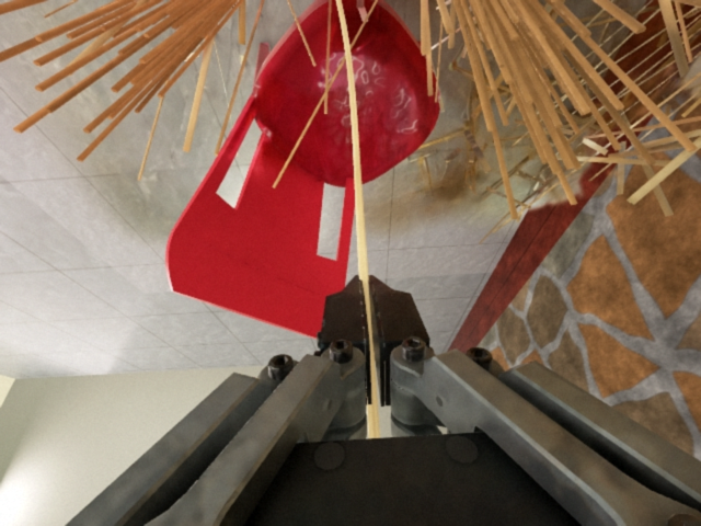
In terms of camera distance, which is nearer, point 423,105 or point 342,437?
point 342,437

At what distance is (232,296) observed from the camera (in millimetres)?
471

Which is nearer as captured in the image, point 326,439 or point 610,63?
point 326,439

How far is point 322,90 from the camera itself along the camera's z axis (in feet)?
1.80

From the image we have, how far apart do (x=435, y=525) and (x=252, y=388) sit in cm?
3.2

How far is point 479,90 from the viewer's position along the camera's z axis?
0.599ft

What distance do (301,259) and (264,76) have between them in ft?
1.00

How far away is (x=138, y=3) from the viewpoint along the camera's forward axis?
19.1 cm

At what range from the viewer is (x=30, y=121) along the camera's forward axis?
0.14m

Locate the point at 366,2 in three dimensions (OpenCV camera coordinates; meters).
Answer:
(0.022, -0.354, 0.438)

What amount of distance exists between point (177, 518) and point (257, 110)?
0.62 m

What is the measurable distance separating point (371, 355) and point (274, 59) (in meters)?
0.53

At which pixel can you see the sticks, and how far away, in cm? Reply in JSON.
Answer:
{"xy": [205, 15], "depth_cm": 19.1}

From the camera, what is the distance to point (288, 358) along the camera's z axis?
0.219 ft

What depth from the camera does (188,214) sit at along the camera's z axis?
1.438 ft

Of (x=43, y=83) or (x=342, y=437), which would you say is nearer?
(x=342, y=437)

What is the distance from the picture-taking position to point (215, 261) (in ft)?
1.52

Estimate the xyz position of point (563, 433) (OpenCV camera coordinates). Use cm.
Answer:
(2.8, 2.3, 4.3)
